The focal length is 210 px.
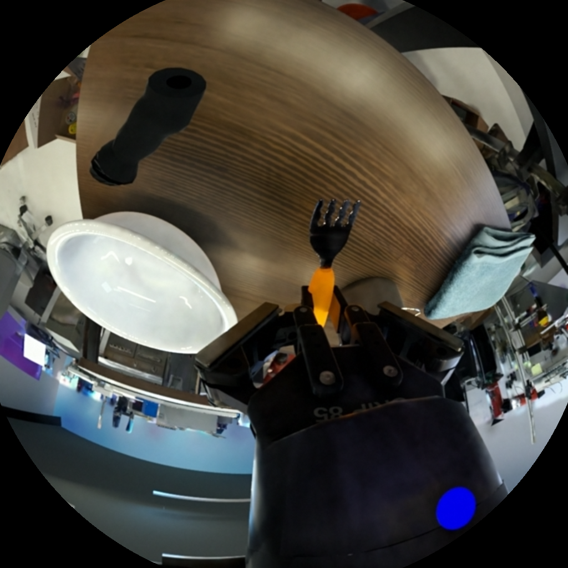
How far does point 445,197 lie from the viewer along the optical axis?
0.470 ft

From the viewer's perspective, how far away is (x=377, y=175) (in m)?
0.138

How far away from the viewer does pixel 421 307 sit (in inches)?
11.52

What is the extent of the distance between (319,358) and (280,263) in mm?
147

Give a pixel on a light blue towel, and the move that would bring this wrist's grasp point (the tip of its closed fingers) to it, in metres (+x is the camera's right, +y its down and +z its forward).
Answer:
[488, 273], offset (0.228, -0.023, 0.008)

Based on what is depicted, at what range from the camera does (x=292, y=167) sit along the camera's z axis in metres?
0.137

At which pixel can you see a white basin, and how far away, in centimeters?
(132, 286), 22.9 centimeters

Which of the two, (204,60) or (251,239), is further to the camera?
(251,239)

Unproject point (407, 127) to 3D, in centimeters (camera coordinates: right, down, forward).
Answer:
(8.7, -11.1, 10.3)

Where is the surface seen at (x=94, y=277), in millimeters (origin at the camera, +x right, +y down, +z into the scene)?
(-225, -8, 180)

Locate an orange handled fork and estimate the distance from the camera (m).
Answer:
(335,235), 0.122 m

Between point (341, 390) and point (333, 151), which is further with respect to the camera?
point (333, 151)

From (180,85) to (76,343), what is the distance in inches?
76.56

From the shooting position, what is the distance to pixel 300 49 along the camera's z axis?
69mm

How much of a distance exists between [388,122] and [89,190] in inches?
10.30

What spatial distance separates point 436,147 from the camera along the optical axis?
110mm

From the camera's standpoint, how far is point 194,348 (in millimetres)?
232

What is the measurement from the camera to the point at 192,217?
0.554 ft

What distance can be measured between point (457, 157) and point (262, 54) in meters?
0.164
